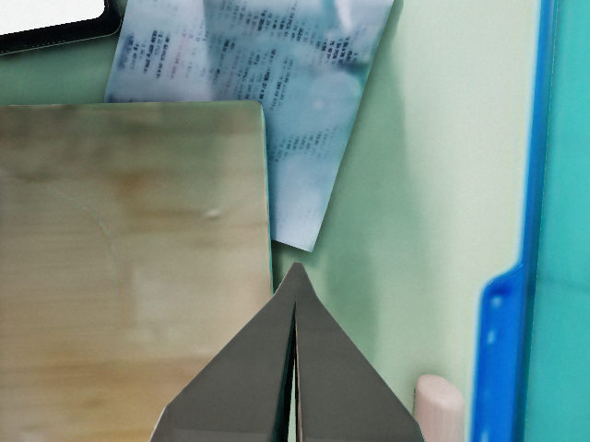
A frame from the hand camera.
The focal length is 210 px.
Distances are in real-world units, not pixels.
> Let me check the distance from the point at (398, 110) to the point at (390, 57).
3.3 cm.
> How long would a straight line from the point at (33, 114) to the point at (443, 117) be?
A) 23.2 cm
B) 2.3 cm
C) 10.7 cm
D) 4.9 cm
A
> what depth is the point at (390, 57) at
A) 4.7 cm
B) 7.9 cm
C) 13.4 cm
D) 22.6 cm
C
> Estimate how far from the lens the point at (275, 47) is.
A) 3.9 cm
B) 7.1 cm
C) 12.8 cm
D) 2.2 cm
C
